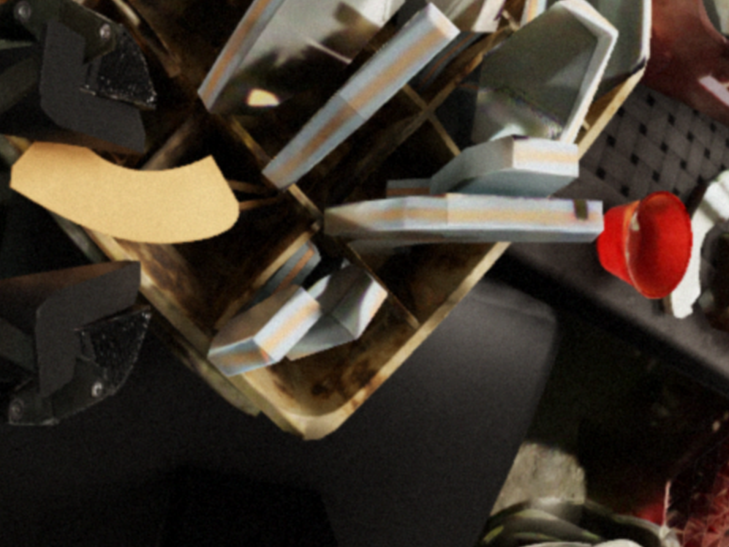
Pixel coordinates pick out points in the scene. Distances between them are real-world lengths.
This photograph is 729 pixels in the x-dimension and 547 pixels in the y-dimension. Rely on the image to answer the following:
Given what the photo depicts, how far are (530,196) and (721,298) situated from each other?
1.238 ft

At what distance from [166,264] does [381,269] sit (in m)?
0.142

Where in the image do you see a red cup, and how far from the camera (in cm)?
[658,253], 38.8 cm

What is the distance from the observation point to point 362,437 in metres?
0.462

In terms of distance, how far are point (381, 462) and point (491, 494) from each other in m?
0.146

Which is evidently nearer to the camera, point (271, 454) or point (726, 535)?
point (271, 454)

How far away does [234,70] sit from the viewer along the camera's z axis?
0.169 meters

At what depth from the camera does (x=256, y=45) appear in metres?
0.160

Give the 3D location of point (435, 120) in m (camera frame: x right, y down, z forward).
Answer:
(0.034, -0.070, 0.223)

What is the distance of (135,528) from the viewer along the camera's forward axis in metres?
0.420

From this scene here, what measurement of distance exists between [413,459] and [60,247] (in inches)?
15.10

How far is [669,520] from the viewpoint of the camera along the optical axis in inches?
27.16

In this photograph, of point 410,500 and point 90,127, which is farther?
point 410,500

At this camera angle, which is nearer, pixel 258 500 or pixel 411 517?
pixel 258 500

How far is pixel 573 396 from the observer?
0.851 meters

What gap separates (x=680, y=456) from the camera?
66.6cm

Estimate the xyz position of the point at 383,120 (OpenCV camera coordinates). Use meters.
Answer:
(0.011, -0.084, 0.270)

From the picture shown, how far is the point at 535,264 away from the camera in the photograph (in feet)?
1.255
